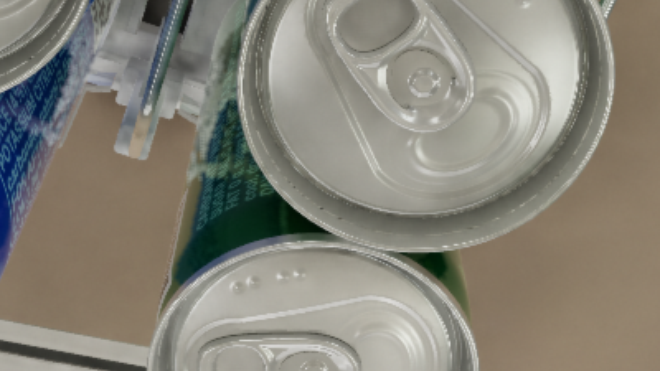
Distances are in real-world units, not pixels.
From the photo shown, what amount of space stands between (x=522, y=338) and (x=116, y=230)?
4.80 inches

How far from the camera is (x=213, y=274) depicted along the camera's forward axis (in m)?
0.186

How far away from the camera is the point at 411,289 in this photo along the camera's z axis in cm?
18.6

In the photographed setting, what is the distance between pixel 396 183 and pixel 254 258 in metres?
0.025

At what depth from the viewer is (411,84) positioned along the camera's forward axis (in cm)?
16.9

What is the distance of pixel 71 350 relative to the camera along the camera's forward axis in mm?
529

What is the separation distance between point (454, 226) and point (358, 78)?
2.9 centimetres

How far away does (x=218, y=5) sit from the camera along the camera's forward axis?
30.0 cm

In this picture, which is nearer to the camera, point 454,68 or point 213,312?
point 454,68

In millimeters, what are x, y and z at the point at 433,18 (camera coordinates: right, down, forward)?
(14, -22, 163)

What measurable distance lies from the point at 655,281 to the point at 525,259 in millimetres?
39

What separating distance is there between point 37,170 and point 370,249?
0.061 metres

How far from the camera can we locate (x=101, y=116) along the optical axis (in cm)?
32.5

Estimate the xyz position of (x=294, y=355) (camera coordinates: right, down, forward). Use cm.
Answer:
(-0.6, 2.6, 19.1)

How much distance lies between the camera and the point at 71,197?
0.337 metres

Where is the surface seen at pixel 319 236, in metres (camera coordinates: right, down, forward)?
(-0.002, 0.007, 0.178)

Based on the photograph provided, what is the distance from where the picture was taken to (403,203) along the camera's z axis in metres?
0.179

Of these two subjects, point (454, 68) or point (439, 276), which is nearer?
point (454, 68)

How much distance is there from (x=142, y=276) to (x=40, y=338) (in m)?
0.195

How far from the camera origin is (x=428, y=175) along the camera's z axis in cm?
17.7
